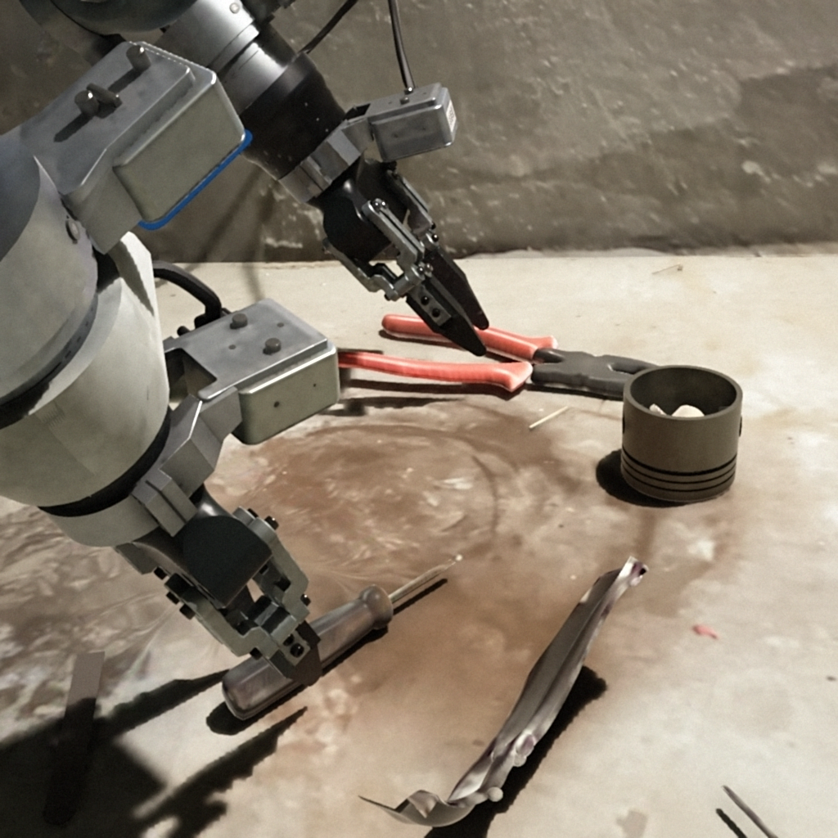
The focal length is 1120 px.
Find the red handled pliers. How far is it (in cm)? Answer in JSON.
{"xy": [550, 374], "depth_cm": 69.9}
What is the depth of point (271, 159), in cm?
62.9
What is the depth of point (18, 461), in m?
0.305
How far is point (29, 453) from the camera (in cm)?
30.4
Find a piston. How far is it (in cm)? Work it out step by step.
Location: (679, 459)
Edge pixels: (622, 431), (740, 435)
Apparent size = √((740 - 622)² + (435 - 431)²) = 118 px
Physical size ≈ 6.1 cm
Depth = focal length × physical size / apparent size = 1120 × 6.1 / 118 = 57.9 cm
